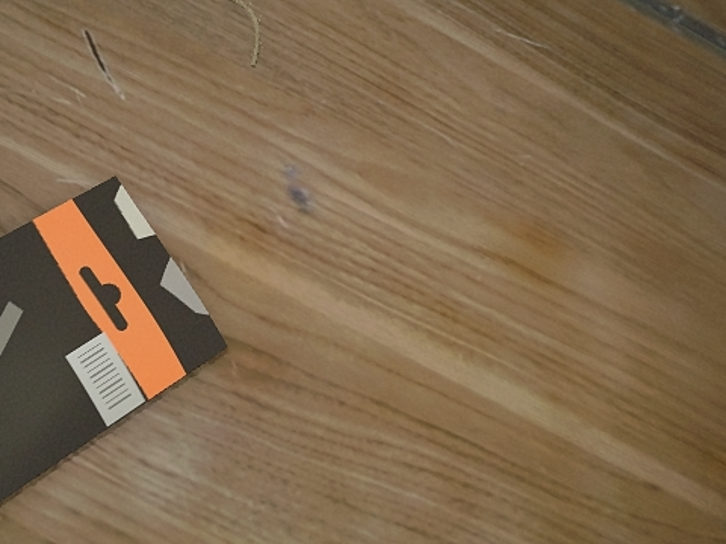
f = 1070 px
[request] What is the true 3D distance from the point at (699, 532) to the point at (599, 218), in centimeters? Roughly is fine. Just the number.
[reply] 16
[request] Can you tell how far the point at (273, 500) is from the camera, in centimeters? Roughly is fine. Just the number.
[reply] 43
[request] what is distance between the point at (708, 191) and the point at (625, 321)
(Unit: centimeters) Roughly is fine. Just the number.
[reply] 10
